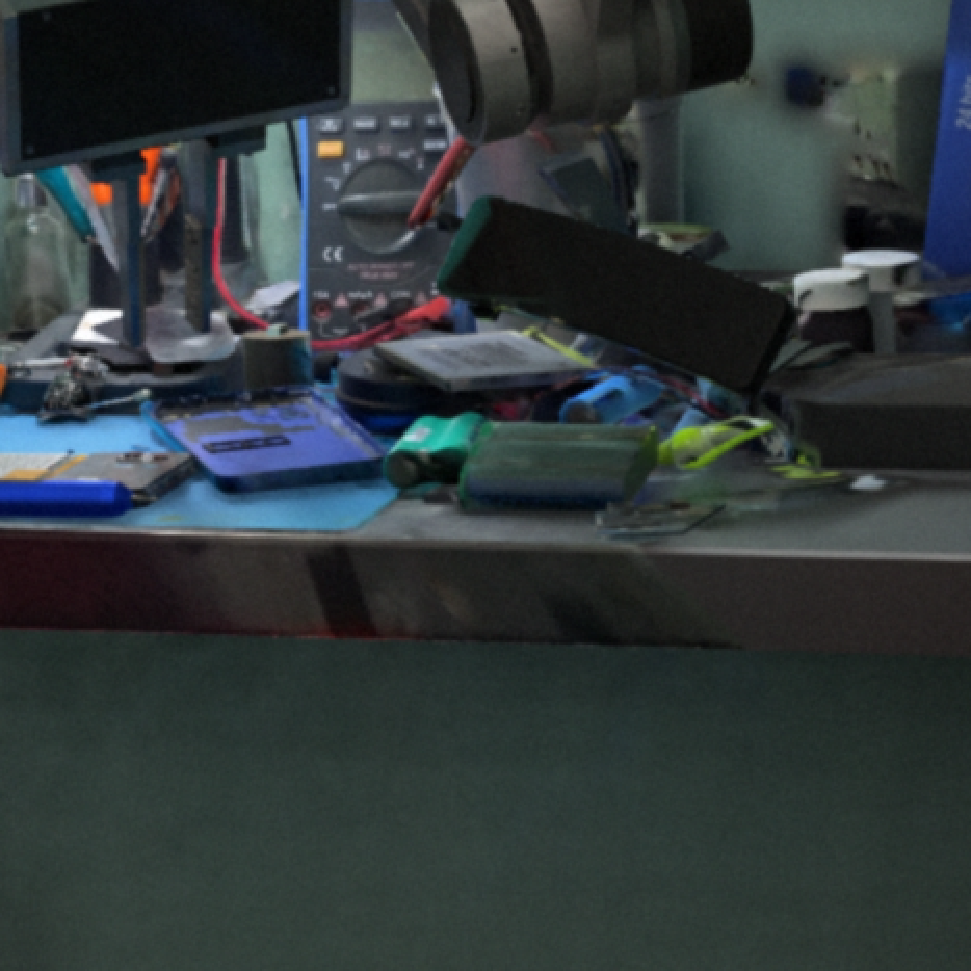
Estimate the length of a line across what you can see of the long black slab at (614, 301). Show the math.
Actual size: about 4.6 cm
Opposite edges: (601, 340), (636, 239)
Size in the image = sqrt((636 - 601)^2 + (340 - 239)^2) = 107 px
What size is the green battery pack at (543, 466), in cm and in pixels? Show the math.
Actual size: about 7.9 cm
Opposite edges: (466, 463), (650, 472)
Size in the image = sqrt((650 - 466)^2 + (472 - 463)^2) = 184 px
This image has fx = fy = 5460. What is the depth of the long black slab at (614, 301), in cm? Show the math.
Depth = focal length * actual size / size in the image = 5460 * 4.6 / 107 = 234.7 cm
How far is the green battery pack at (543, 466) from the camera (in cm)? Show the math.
Depth = focal length * actual size / size in the image = 5460 * 7.9 / 184 = 234.4 cm
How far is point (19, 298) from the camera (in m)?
2.731
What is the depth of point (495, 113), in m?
2.069
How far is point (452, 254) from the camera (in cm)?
234.2
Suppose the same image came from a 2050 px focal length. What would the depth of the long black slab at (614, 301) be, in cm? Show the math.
Depth = focal length * actual size / size in the image = 2050 * 4.6 / 107 = 88.1 cm
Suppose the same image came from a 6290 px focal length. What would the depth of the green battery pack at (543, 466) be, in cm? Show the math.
Depth = focal length * actual size / size in the image = 6290 * 7.9 / 184 = 270.1 cm
